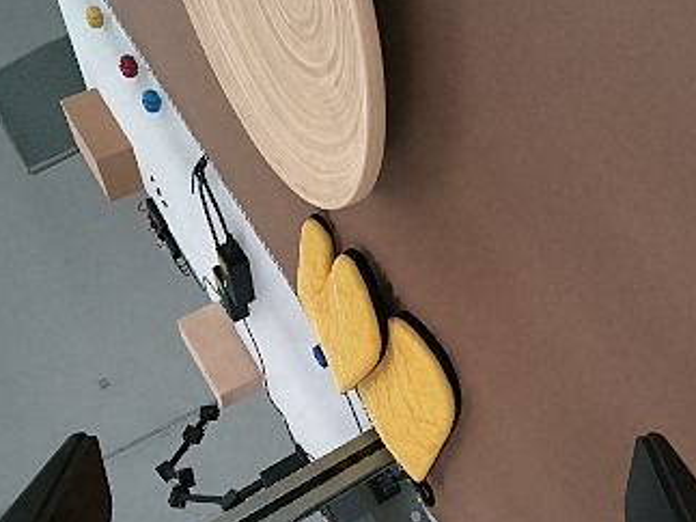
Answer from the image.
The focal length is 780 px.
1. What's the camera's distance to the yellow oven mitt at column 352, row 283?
It's about 64.8 centimeters away.
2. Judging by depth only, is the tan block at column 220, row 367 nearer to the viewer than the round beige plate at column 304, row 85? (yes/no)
no
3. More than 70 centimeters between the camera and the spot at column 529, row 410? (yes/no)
no
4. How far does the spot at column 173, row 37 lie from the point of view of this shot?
Roughly 91.4 centimeters.
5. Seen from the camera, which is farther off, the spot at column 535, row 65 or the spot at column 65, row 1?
The spot at column 65, row 1 sits farther back.
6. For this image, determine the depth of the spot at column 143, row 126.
Somewhere near 141.4 centimeters.
